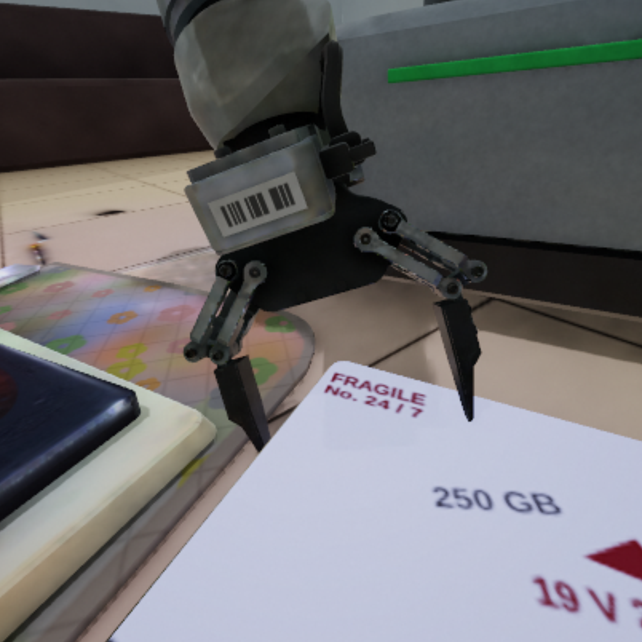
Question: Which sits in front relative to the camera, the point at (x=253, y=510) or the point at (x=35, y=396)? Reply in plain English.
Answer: the point at (x=253, y=510)

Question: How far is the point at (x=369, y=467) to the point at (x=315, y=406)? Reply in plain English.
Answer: Straight line: 0.048 metres.

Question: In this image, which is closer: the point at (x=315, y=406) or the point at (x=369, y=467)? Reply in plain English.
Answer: The point at (x=369, y=467), I think.

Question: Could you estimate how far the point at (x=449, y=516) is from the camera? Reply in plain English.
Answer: That's 0.154 metres.

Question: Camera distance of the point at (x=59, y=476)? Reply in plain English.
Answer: It's about 0.201 metres away.

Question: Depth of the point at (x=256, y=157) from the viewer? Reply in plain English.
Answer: That's 0.111 metres.

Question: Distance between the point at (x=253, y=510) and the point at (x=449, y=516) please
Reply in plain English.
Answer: They're about 0.077 metres apart.

